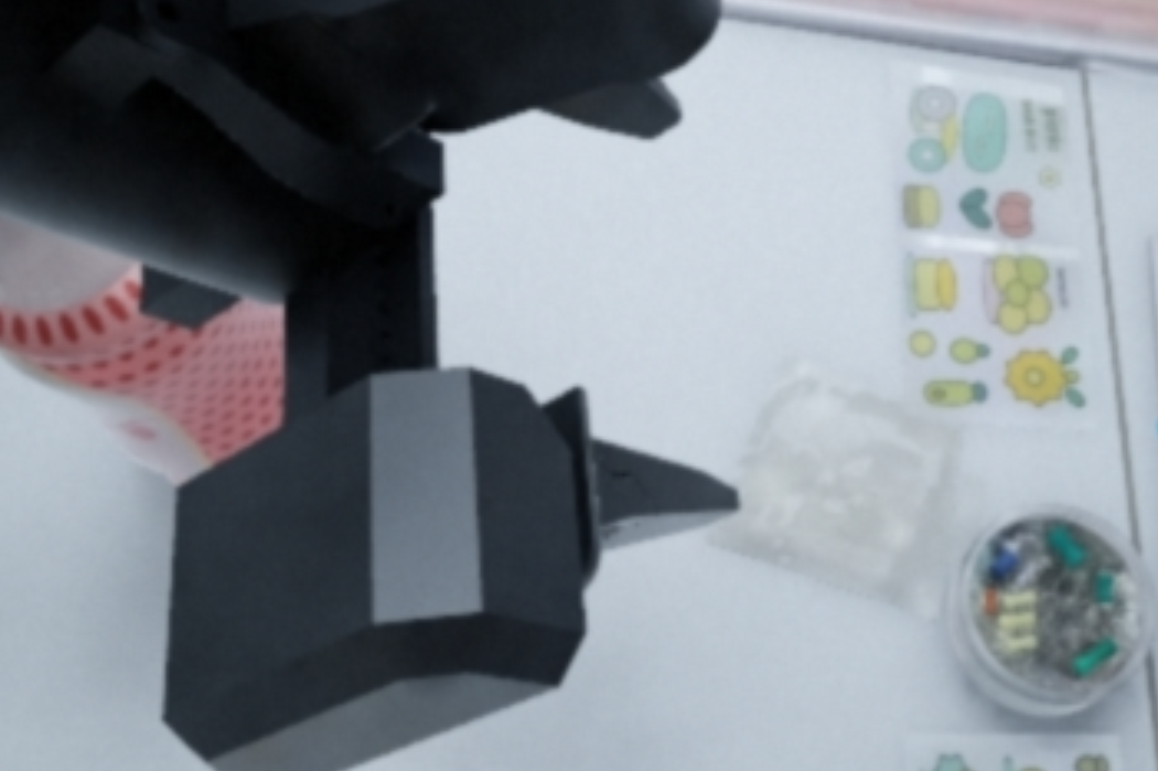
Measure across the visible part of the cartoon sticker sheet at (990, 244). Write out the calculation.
Physical span ≈ 6.7 cm
Opposite edges: (897, 249), (1078, 241)
Apparent span = sqrt((1078 - 897)^2 + (249 - 241)^2) = 181 px
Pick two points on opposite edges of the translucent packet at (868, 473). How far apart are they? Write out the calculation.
Physical span ≈ 6.8 cm
Opposite edges: (823, 581), (900, 400)
Apparent span = sqrt((900 - 823)^2 + (581 - 400)^2) = 197 px
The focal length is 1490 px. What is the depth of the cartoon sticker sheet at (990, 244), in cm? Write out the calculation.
Distance = focal length * physical span / apparent span = 1490 * 6.7 / 181 = 55.2 cm
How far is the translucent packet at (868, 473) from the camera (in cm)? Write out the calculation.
Distance = focal length * physical span / apparent span = 1490 * 6.8 / 197 = 51.4 cm
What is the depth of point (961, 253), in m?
0.54
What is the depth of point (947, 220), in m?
0.55
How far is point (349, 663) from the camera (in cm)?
18.2
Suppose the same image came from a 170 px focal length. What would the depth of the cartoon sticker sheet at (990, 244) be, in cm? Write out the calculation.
Distance = focal length * physical span / apparent span = 170 * 6.7 / 181 = 6.3 cm
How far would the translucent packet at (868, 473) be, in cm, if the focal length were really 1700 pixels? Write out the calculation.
Distance = focal length * physical span / apparent span = 1700 * 6.8 / 197 = 58.7 cm
